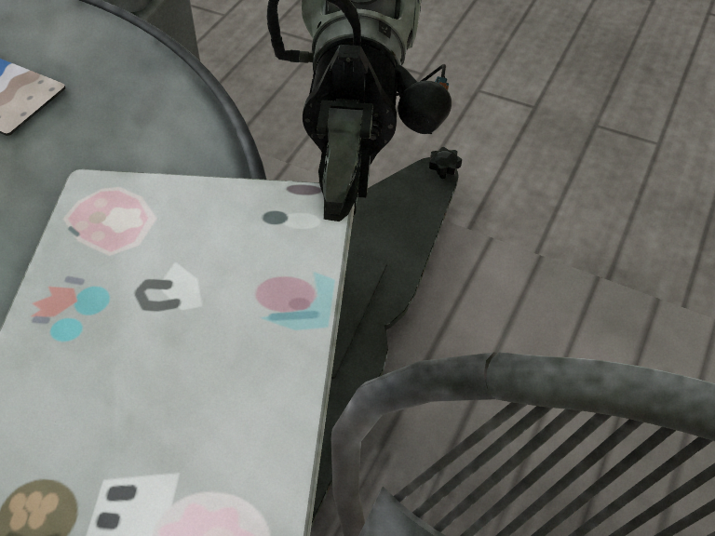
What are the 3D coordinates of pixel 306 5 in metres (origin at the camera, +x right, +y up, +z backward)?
(-0.046, 0.236, -0.703)

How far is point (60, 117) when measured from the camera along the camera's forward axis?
0.679m

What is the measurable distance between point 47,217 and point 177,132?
133mm

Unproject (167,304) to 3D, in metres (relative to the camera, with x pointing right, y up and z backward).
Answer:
(-0.127, -0.025, -0.521)

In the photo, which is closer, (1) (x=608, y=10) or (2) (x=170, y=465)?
(2) (x=170, y=465)

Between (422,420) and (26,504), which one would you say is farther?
(422,420)

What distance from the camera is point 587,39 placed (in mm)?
1990

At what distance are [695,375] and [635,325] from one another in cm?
13.1

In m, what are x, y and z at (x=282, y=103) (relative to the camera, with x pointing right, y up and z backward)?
(-0.174, 0.382, -1.821)

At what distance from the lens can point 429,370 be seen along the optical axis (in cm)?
63.6

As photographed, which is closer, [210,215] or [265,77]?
[210,215]

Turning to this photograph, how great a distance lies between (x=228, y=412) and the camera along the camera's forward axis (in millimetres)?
472

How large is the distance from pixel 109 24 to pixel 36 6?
0.085 meters

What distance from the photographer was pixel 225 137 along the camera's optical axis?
667 millimetres

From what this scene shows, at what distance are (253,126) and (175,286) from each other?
1289 millimetres

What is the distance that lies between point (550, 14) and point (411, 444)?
4.239 ft

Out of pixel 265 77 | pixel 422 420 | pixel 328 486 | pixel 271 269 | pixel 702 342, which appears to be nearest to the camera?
pixel 271 269

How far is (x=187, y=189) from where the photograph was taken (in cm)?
58.6

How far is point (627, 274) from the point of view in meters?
1.511

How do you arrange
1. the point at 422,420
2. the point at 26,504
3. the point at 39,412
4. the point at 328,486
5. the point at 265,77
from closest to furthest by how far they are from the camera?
the point at 26,504 → the point at 39,412 → the point at 328,486 → the point at 422,420 → the point at 265,77

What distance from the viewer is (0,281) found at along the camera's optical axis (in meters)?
0.566

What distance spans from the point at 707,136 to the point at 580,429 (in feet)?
4.527

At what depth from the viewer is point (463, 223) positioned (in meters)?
1.589
